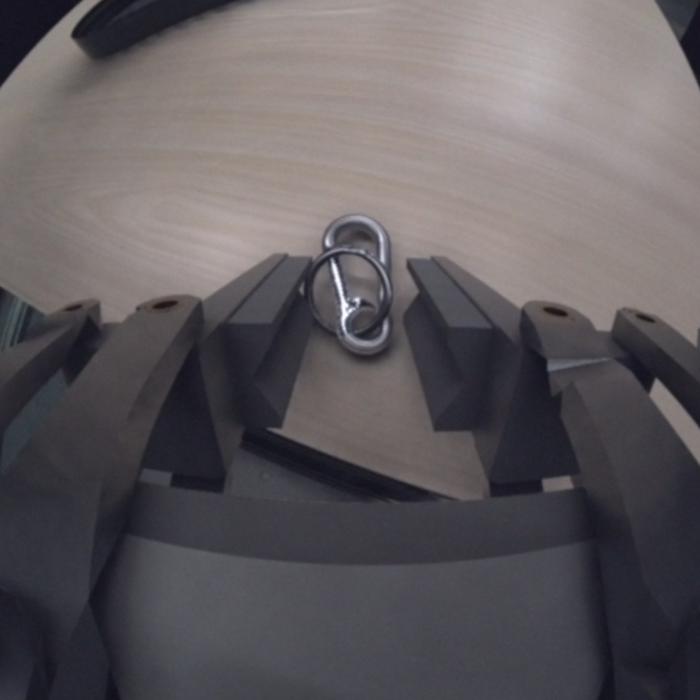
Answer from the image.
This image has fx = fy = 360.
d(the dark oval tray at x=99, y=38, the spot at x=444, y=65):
27.3 cm
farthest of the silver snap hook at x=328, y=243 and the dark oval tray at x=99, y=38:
The dark oval tray
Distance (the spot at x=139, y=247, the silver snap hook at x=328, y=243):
9.0 cm
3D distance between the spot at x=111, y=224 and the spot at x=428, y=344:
15.9 cm
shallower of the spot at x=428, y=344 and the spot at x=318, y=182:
The spot at x=428, y=344
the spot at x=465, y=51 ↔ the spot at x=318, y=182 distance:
11.8 cm
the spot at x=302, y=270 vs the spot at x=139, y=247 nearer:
The spot at x=302, y=270
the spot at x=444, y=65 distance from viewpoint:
13.9 cm
